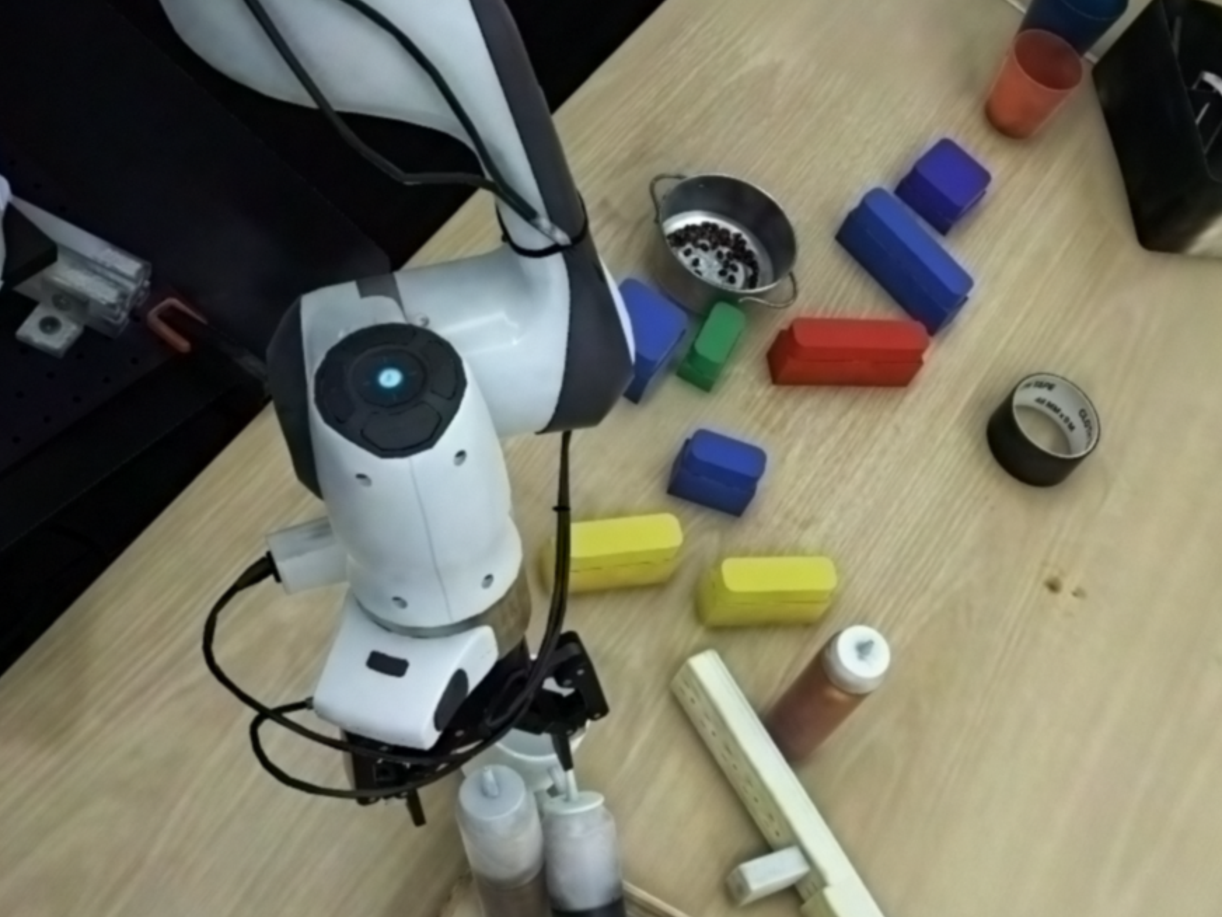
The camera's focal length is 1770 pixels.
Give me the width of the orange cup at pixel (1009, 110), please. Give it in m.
about 0.07 m
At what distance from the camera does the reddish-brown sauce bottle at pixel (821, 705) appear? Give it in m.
about 1.25 m
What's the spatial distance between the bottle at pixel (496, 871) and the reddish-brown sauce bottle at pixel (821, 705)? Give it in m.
about 0.26 m
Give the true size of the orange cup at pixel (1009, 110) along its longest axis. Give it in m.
about 0.10 m
